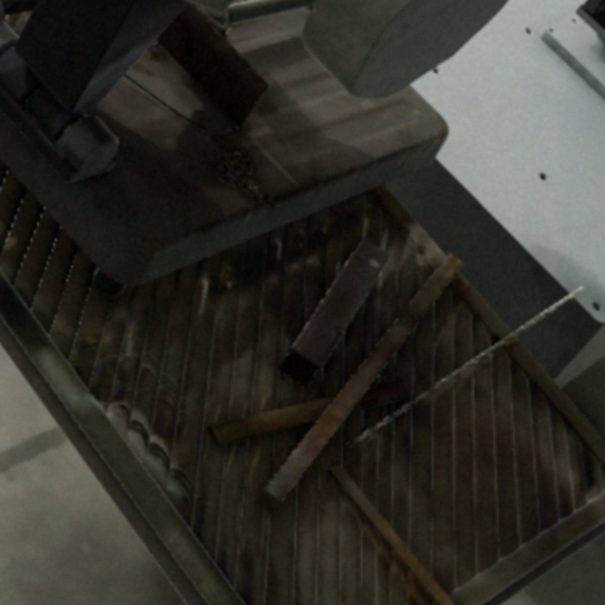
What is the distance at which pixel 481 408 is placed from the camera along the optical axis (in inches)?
53.48

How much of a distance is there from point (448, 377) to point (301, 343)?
15.3 centimetres

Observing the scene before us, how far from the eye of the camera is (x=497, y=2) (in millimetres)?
1185

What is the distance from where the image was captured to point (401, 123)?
4.913ft

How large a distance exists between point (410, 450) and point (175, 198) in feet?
0.910

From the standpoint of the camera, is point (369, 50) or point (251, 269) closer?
point (369, 50)

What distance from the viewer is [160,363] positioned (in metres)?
1.229

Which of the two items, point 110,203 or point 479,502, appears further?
point 479,502

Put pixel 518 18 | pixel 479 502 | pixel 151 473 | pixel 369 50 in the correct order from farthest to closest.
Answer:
pixel 518 18
pixel 479 502
pixel 151 473
pixel 369 50

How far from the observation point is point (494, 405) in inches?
54.04

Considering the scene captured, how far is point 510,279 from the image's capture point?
71.41 inches

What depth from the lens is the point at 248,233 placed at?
51.62 inches

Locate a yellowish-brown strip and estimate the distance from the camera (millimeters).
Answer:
(295, 416), 1246 millimeters

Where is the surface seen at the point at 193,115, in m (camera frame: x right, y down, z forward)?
(-0.091, -0.155, 1.324)

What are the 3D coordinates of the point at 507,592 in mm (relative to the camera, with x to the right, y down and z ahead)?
(160, 228, 1256)

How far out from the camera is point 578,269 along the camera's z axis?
180.7cm

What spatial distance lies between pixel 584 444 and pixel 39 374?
489 mm

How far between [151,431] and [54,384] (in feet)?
0.261

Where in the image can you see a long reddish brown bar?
(324, 340)
